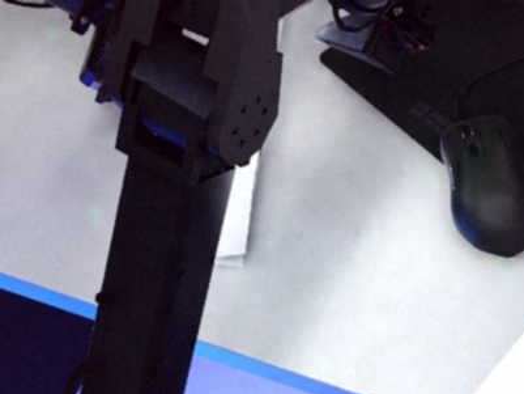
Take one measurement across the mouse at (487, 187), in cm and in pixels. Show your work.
True span ≈ 11.5 cm
Edges: (465, 120), (511, 257)
Span in the image = √((511 − 465)² + (257 − 120)²) = 145 px
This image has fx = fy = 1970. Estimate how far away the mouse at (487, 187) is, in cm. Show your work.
Distance = focal length × true span ÷ span in the image = 1970 × 11.5 ÷ 145 = 156.2 cm
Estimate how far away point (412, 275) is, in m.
1.496
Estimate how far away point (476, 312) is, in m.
1.473
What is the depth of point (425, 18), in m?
1.451
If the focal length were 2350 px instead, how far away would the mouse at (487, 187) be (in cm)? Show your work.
Distance = focal length × true span ÷ span in the image = 2350 × 11.5 ÷ 145 = 186.4 cm
